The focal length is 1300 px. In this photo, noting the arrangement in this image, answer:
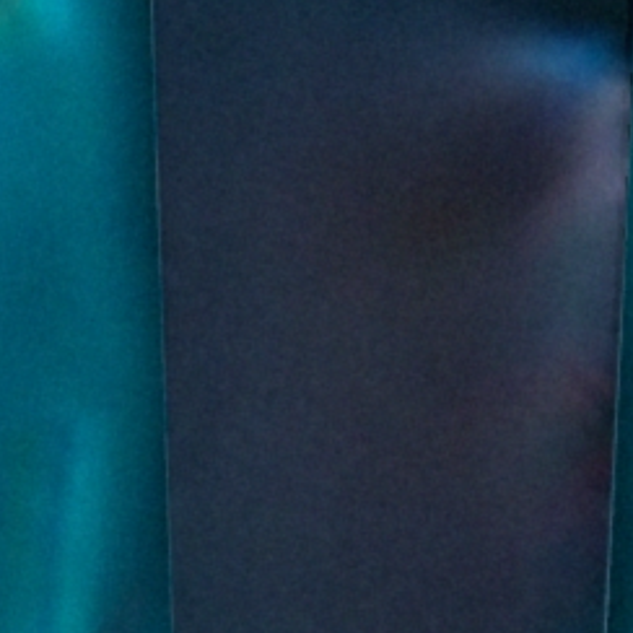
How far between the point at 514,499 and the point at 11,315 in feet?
0.219

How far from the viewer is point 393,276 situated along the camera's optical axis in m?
0.151

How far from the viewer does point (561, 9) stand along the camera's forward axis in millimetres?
141

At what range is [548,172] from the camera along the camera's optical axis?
146 mm

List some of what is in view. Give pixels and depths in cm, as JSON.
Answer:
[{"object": "dark phone", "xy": [390, 265], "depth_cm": 15.0}]

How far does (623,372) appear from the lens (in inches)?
6.42

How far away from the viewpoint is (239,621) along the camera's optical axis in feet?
0.542

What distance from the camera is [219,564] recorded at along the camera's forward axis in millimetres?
163

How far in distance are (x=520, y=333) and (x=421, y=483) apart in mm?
22

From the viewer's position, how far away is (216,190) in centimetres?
14.9

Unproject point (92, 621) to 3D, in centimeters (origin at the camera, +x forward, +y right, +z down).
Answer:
(17.7, -3.1, 4.2)

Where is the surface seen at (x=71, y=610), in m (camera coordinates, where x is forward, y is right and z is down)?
(0.177, -0.034, 0.040)

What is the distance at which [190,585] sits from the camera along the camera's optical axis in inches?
6.46

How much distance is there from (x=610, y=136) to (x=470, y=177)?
0.016 m

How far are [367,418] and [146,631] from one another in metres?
0.048
